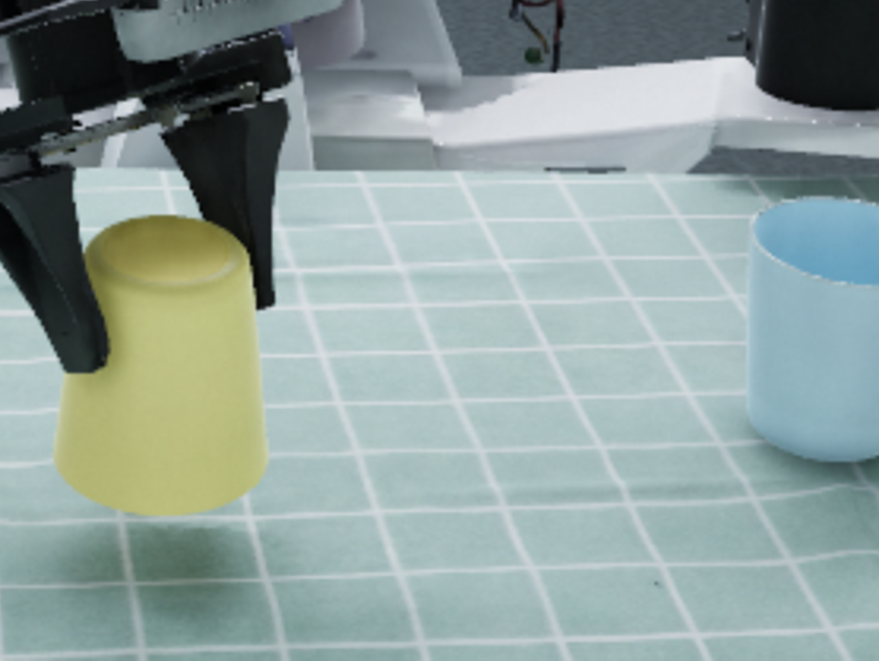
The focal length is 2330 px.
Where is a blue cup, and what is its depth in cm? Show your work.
Location: (855, 368)
Edge pixels: (837, 199), (837, 461)
Size in the image = 461 - 199 = 262 px
True size ≈ 10.3 cm
Distance from the camera = focal length * true size / size in the image = 2330 * 10.3 / 262 = 91.6 cm
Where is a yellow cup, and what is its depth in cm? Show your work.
Location: (194, 412)
Edge pixels: (161, 215), (161, 514)
Size in the image = 514 - 215 = 299 px
True size ≈ 10.2 cm
Distance from the camera = focal length * true size / size in the image = 2330 * 10.2 / 299 = 79.5 cm
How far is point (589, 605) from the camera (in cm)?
80.0
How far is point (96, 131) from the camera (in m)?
0.786
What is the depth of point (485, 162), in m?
1.259
